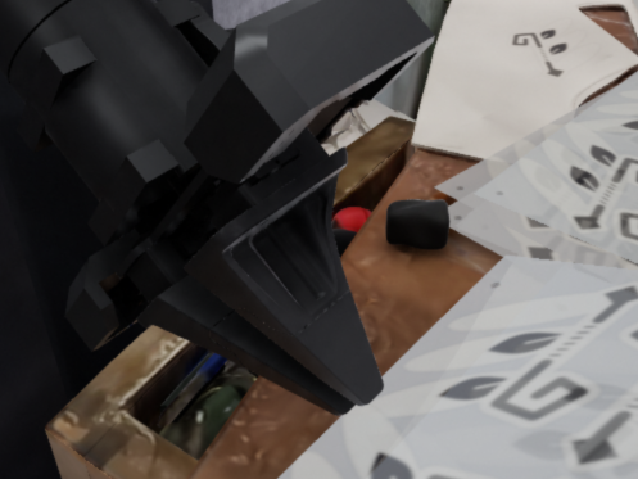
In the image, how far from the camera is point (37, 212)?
2.123ft

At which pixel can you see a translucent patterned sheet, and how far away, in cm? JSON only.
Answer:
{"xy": [493, 167], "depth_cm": 44.6}

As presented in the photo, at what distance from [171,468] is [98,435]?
47 millimetres

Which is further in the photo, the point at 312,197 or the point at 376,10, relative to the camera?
the point at 312,197

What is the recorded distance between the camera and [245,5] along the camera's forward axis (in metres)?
1.11

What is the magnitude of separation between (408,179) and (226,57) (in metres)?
0.28

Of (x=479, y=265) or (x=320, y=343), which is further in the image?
(x=479, y=265)

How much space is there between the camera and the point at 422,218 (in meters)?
0.39

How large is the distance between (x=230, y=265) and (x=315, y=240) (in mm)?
37

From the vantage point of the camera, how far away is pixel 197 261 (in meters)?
0.23

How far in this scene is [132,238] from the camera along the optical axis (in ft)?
1.00

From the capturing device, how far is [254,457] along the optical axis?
0.976ft

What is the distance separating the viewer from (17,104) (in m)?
0.58

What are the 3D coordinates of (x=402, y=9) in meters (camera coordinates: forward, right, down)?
(0.205, 0.021, -0.059)

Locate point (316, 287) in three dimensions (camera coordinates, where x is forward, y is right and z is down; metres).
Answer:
(0.250, -0.001, 0.015)

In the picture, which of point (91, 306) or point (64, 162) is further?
point (64, 162)

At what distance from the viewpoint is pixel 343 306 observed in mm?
253

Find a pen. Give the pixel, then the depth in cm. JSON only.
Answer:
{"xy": [217, 364], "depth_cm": 46.0}
